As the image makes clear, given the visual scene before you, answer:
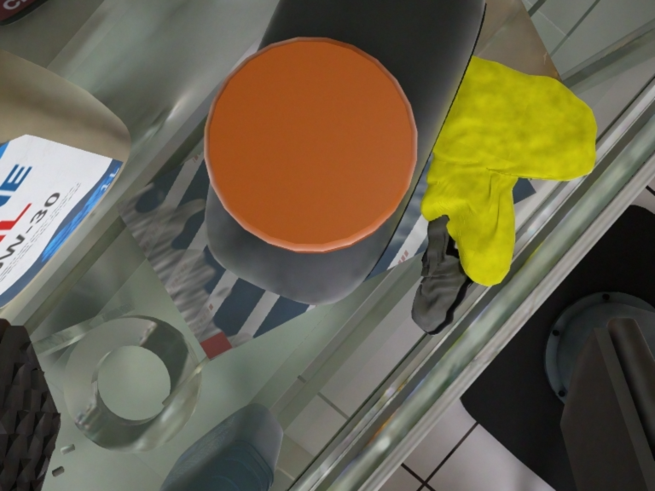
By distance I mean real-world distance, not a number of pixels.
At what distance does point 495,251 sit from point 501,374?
3.055 feet

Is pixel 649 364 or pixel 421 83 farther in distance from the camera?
pixel 421 83

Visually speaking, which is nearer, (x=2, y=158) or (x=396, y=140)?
(x=396, y=140)

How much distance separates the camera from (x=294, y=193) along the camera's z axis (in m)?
0.15

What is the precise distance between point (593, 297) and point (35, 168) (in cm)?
110.4

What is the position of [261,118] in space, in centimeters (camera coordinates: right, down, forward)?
(-1.3, -2.5, 15.3)

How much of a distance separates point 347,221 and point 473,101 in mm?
237

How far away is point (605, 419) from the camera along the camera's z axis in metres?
0.11

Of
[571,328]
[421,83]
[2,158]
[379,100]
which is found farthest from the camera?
[571,328]

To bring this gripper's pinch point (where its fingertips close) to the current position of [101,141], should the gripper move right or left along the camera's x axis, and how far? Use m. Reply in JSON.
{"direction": "left", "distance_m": 0.096}

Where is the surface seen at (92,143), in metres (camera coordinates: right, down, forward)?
(-0.100, -0.043, 0.329)

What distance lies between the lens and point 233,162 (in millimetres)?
153

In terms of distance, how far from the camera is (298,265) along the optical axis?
0.20 metres

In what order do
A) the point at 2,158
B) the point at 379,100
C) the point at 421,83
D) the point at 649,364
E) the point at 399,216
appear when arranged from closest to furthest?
1. the point at 649,364
2. the point at 379,100
3. the point at 421,83
4. the point at 399,216
5. the point at 2,158

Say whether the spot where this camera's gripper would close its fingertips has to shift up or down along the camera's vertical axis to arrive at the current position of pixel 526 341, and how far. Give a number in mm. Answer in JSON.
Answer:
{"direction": "down", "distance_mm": 135}

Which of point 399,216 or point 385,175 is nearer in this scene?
point 385,175

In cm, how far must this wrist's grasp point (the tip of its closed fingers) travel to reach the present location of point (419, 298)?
26.0

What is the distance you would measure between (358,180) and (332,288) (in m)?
0.07

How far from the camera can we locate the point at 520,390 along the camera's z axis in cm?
126.0

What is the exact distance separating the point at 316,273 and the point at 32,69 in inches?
6.70

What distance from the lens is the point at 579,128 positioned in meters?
0.38

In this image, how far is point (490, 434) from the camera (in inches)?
49.68

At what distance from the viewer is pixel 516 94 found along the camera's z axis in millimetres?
376

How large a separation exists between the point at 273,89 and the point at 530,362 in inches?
46.37

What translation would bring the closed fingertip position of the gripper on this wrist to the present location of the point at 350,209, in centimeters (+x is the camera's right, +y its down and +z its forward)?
(0.7, -2.7, 3.3)

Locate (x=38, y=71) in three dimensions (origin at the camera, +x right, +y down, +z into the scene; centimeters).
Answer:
(-11.6, -7.0, 31.2)

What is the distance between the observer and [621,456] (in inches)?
4.00
